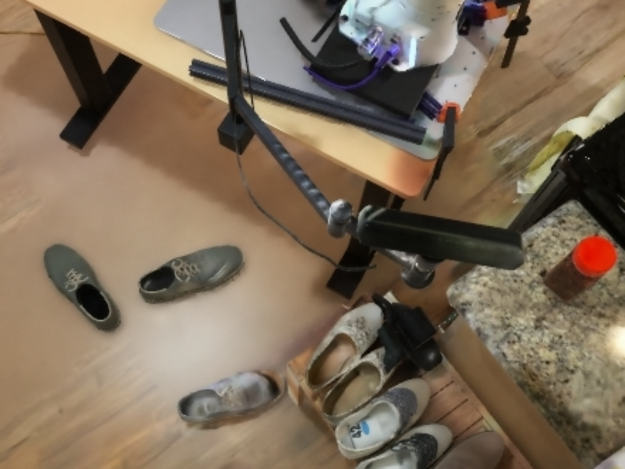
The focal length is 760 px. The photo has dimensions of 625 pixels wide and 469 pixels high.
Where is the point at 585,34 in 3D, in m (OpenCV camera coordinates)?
(0.862, -0.632, 2.438)

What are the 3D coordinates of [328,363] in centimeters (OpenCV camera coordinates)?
(3.4, 27.0, 160.0)

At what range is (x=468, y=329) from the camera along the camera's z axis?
4.719 feet

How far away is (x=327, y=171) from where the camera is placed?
2.25m

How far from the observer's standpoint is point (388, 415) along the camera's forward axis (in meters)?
1.57

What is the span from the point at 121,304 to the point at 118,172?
0.41m

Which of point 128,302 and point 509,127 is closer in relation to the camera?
point 128,302

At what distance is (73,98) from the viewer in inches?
91.20

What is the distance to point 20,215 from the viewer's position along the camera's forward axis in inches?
85.88

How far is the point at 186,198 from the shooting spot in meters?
2.21

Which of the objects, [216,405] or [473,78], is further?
[216,405]

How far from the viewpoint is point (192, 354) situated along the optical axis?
6.757 ft

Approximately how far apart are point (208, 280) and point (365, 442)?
715mm

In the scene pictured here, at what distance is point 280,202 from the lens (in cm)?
221.8

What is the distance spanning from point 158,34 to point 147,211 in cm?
81.6

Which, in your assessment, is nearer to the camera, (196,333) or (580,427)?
(580,427)

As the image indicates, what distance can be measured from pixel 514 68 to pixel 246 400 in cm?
131.0
